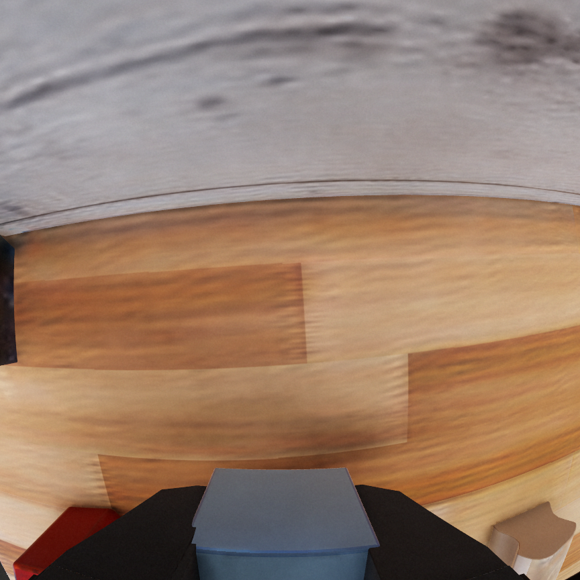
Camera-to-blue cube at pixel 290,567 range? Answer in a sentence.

The depth of the blue cube at pixel 290,567 is 3.8cm.

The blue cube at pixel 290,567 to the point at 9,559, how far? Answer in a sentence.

The direct distance between the blue cube at pixel 290,567 and the point at 9,559 works out to 17.8cm.

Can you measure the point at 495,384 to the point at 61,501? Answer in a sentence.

As the crow flies, the point at 495,384 to the point at 61,501 is 16.8cm.

